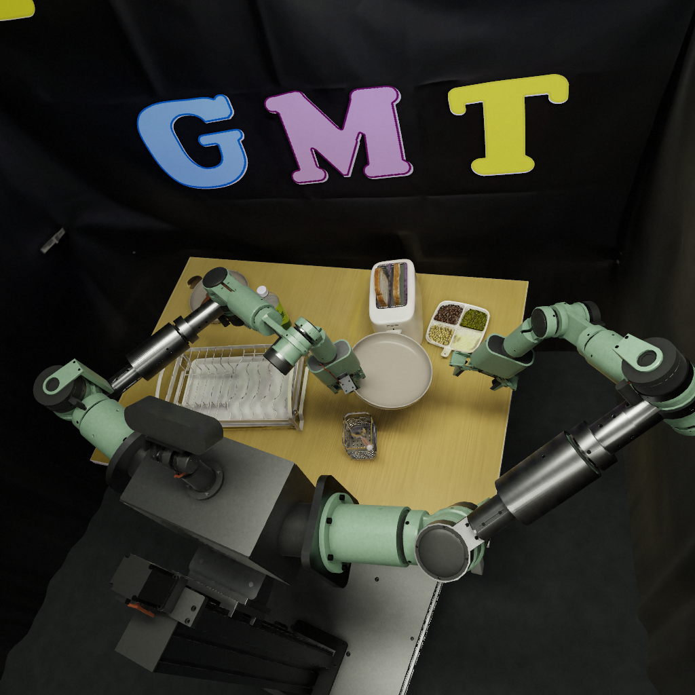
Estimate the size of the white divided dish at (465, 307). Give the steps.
Physical size ≈ 16.7 cm
Edges: (430, 321), (482, 338)
Size in pixels = √((482 - 430)² + (338 - 321)²) = 55 px
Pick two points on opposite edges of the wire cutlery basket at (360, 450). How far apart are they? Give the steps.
Physical size ≈ 13.3 cm
Edges: (359, 412), (359, 460)
Size in pixels = 460 - 412 = 48 px
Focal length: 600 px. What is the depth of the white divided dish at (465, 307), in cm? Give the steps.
Distance from the camera = focal length · physical size / size in pixels = 600 · 16.7 / 55 = 182.2 cm
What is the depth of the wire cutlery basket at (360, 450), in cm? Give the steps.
Distance from the camera = focal length · physical size / size in pixels = 600 · 13.3 / 48 = 166.2 cm
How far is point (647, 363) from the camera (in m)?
0.72
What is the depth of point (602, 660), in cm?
188.9
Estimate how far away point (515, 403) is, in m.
2.40
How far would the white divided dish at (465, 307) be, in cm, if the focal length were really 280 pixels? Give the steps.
Distance from the camera = focal length · physical size / size in pixels = 280 · 16.7 / 55 = 85.0 cm
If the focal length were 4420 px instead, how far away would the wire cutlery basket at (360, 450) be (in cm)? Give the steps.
Distance from the camera = focal length · physical size / size in pixels = 4420 · 13.3 / 48 = 1224.7 cm
